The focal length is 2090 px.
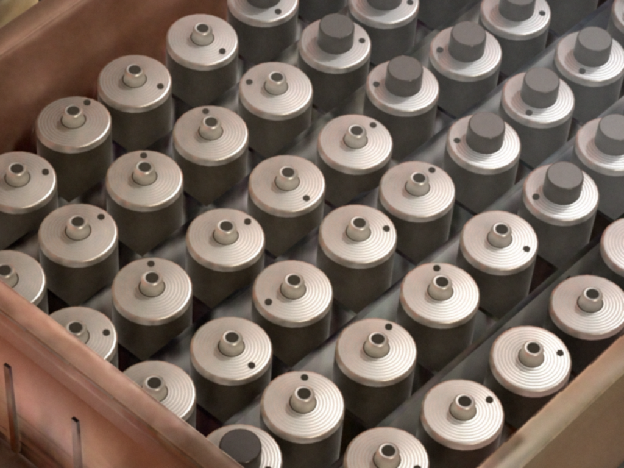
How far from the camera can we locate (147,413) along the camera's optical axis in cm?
78.5

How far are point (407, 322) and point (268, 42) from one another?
0.181m

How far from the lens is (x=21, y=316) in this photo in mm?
812

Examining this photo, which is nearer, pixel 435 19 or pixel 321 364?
pixel 321 364

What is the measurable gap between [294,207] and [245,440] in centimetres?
13.2

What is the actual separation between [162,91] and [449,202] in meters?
0.142

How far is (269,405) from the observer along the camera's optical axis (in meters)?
0.838

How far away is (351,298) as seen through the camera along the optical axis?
2.979 ft

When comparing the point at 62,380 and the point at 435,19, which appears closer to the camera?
the point at 62,380

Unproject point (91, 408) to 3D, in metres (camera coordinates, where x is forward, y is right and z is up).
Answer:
(0.833, -0.088, -0.070)

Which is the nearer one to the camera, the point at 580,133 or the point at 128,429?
the point at 128,429

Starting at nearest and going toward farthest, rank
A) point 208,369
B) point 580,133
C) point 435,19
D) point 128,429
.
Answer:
point 128,429 < point 208,369 < point 580,133 < point 435,19

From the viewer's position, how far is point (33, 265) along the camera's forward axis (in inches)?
34.56

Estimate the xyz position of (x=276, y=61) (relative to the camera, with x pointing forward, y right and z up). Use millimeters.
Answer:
(987, -17, 81)

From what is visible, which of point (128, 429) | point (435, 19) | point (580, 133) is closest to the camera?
point (128, 429)

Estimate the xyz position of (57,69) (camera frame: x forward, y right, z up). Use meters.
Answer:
(0.945, -0.115, 0.075)

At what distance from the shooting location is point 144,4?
3.186ft

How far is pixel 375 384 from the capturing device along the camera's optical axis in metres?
0.850

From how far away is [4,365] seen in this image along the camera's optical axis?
0.864m

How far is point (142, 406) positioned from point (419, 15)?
0.312 m

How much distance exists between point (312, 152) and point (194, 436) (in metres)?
0.227

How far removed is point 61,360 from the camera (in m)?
0.801

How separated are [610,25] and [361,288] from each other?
0.663ft
